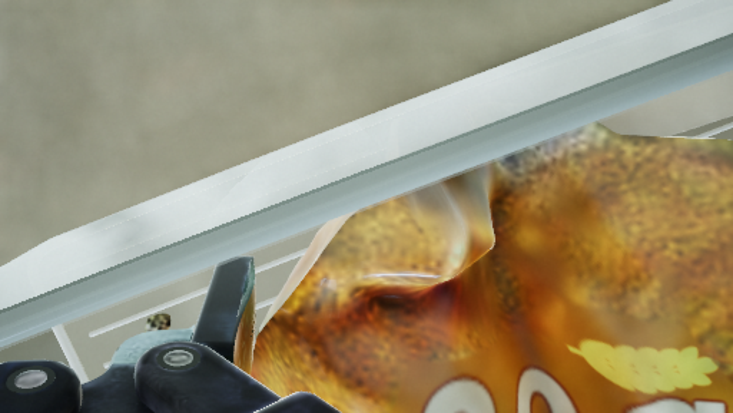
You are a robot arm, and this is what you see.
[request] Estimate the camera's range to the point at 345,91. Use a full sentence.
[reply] The distance between the lens and the point at 345,91 is 21.4 centimeters.
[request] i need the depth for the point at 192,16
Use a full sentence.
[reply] In camera coordinates, the point at 192,16 has a depth of 20.8 centimeters.
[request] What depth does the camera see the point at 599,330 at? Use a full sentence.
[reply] The point at 599,330 is at a depth of 14.4 centimeters.
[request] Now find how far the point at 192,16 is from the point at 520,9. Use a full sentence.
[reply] The segment joining the point at 520,9 and the point at 192,16 has a length of 8.8 centimeters.
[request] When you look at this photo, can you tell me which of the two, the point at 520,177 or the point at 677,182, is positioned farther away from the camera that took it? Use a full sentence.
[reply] As for the point at 520,177 and the point at 677,182, the farther away is the point at 520,177.
